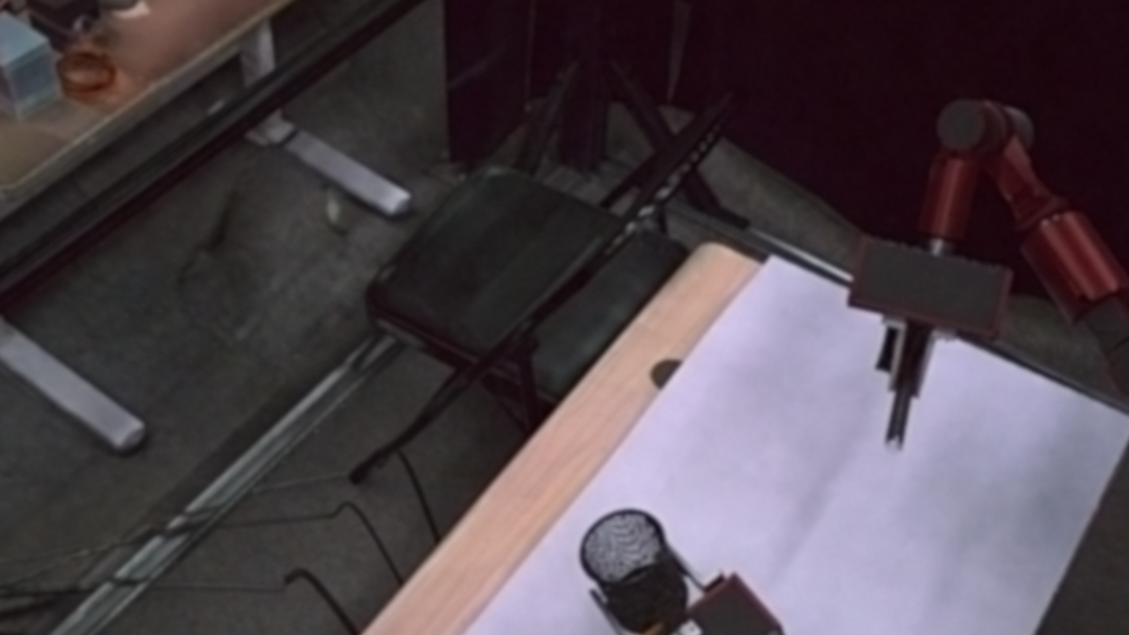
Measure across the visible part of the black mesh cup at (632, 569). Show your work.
True size ≈ 8.3 cm
Endpoints: (600, 590), (667, 548)
Size in pixels = √((667 - 600)² + (590 - 548)²) = 79 px
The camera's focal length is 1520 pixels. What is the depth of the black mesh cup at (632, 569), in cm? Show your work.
Depth = focal length · true size / size in pixels = 1520 · 8.3 / 79 = 159.7 cm
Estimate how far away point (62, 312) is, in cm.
289.6
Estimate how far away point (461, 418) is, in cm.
268.2
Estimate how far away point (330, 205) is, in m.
3.10
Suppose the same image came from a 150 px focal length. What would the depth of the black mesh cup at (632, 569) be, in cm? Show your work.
Depth = focal length · true size / size in pixels = 150 · 8.3 / 79 = 15.8 cm
